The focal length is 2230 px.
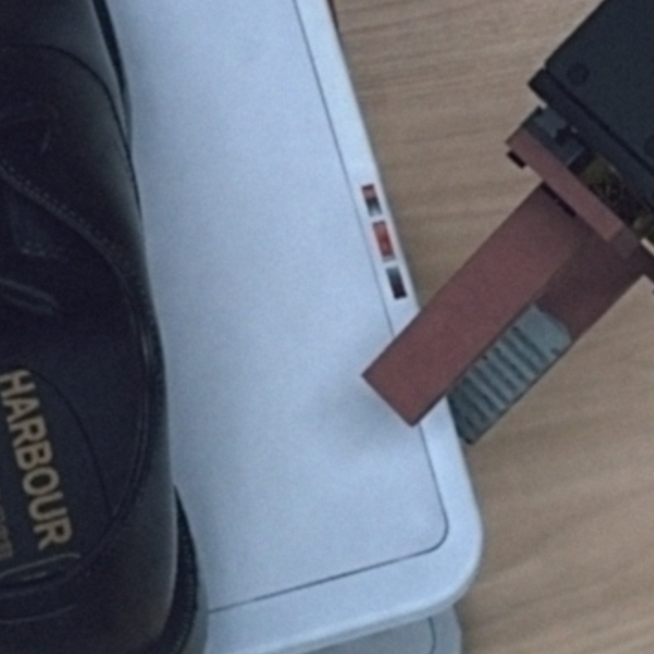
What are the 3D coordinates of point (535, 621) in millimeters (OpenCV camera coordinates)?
(71, 100, 764)

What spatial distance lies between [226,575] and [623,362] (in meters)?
0.243

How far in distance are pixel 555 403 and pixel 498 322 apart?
225 millimetres

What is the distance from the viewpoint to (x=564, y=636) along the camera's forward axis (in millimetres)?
761

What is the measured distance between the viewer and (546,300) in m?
0.639

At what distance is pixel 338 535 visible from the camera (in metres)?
0.603

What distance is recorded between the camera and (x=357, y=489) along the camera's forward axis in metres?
0.608

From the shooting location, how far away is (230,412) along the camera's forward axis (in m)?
0.616

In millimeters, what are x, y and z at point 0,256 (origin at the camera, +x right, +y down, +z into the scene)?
(-78, -17, 532)

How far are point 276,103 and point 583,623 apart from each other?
0.226 metres

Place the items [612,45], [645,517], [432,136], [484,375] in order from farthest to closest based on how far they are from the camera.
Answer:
[432,136]
[645,517]
[484,375]
[612,45]

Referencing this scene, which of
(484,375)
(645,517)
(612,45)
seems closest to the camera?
(612,45)

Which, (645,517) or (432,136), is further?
(432,136)

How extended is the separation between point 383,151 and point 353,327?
0.714ft

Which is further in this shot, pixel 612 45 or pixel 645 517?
pixel 645 517

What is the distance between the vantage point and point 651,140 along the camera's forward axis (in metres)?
0.533

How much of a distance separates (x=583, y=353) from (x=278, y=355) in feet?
0.675

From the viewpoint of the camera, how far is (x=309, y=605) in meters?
0.597

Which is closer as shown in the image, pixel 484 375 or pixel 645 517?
pixel 484 375

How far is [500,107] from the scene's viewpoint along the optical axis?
32.90 inches

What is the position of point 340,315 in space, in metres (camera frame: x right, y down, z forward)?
(0.004, -0.003, 0.625)

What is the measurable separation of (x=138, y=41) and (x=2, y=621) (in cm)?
21.6

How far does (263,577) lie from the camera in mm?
600
